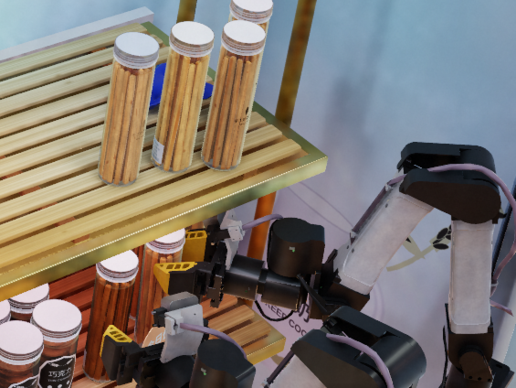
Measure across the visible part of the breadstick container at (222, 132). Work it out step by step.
Real size ≈ 5.2 cm
Edge pixels: (210, 104), (250, 111)
Size in the image = sqrt((250 - 210)^2 + (111 - 104)^2) = 41 px
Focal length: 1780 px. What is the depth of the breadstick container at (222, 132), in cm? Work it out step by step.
Depth = focal length * real size / size in the image = 1780 * 5.2 / 41 = 225.8 cm
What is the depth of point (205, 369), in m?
2.127
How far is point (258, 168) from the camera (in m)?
2.400
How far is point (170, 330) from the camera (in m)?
2.177
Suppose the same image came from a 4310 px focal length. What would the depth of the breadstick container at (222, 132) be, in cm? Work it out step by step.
Depth = focal length * real size / size in the image = 4310 * 5.2 / 41 = 546.6 cm
